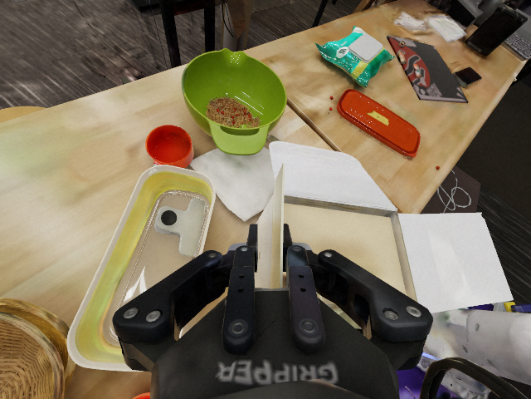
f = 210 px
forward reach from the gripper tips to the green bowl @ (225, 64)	32.6 cm
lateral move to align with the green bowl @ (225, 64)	8.3 cm left
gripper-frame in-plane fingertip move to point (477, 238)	21.9 cm right, then 2.4 cm down
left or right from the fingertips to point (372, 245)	right
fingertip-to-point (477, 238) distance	22.3 cm
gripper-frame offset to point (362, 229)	11.0 cm right, then 2.8 cm down, then 6.2 cm forward
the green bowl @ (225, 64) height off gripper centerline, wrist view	20.3 cm up
